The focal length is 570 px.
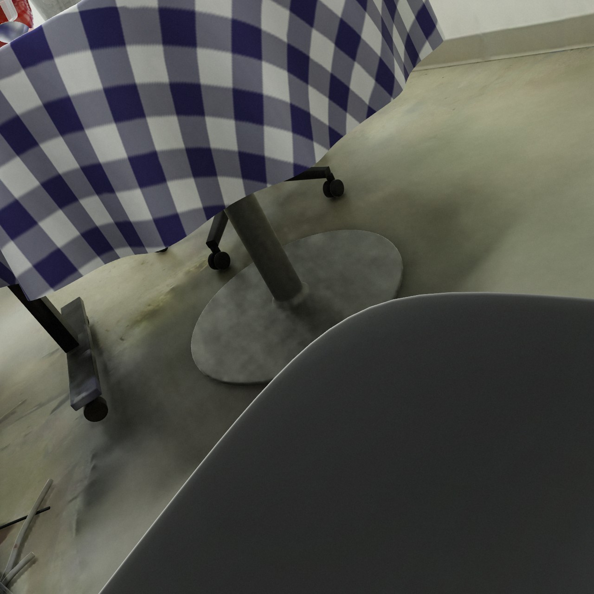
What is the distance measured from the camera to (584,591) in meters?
0.218

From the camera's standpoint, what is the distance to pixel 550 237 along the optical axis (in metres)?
1.160

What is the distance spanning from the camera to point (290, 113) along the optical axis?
2.364 feet

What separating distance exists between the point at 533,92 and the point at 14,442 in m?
1.779

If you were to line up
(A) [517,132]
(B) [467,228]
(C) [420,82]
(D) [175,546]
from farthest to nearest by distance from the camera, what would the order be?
(C) [420,82] > (A) [517,132] > (B) [467,228] > (D) [175,546]

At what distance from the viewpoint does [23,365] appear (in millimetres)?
1792

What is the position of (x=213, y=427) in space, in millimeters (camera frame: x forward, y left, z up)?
(1151, 168, -263)

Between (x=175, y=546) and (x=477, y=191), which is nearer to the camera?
(x=175, y=546)

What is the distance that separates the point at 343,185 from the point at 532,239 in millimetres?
708

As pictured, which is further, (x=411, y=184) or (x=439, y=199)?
(x=411, y=184)

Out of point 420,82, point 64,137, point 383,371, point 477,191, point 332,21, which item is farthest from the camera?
point 420,82

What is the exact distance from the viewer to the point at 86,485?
1.182m

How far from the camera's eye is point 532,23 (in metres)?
1.924

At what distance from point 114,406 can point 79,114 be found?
86.9cm

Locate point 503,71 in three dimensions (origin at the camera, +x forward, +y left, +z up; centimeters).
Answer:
(199.1, -72.1, 78.9)

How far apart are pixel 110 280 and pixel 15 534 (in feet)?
3.454

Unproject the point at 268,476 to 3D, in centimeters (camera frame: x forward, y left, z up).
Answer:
(33.6, 1.7, -10.6)

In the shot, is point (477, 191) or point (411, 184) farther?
point (411, 184)

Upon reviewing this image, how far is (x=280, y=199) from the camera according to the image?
6.390 feet

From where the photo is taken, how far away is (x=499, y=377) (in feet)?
1.047

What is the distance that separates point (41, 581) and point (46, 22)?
36.19 inches

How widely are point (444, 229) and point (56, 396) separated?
1.105 meters

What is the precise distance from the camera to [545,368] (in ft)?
1.021
